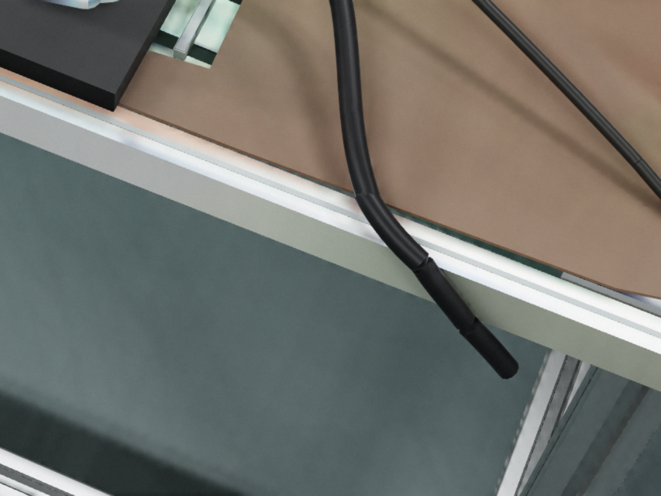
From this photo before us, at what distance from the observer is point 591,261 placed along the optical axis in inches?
34.82

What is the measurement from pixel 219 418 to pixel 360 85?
2.646ft

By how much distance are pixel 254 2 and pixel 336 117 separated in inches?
2.97

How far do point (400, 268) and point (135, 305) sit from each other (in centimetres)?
83.0

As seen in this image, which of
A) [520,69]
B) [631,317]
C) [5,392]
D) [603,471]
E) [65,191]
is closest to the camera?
[631,317]

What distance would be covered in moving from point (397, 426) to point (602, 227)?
2.593ft

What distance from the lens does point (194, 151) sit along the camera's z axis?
2.914ft

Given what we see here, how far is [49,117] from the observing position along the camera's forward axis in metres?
0.89

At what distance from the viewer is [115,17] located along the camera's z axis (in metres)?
0.90

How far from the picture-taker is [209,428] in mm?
1639

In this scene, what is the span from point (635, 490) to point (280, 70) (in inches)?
33.67

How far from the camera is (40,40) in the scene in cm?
88.8

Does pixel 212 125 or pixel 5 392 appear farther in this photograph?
pixel 5 392

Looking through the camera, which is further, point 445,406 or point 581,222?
point 445,406

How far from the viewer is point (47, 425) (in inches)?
63.75

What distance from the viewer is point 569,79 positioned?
36.92 inches

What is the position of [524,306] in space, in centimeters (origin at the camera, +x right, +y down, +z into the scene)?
(8.8, 2.7, 87.6)

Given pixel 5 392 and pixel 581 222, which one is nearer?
pixel 581 222

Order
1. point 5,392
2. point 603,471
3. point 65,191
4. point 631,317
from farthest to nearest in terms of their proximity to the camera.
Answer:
point 65,191
point 5,392
point 603,471
point 631,317

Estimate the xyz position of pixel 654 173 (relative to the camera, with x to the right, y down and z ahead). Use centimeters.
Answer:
(15.2, -3.5, 90.0)

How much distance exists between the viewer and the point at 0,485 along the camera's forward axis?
4.569ft

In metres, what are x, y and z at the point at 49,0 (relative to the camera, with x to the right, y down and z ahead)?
(-0.131, -0.115, 0.899)

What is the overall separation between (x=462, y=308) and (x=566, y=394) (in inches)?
25.57
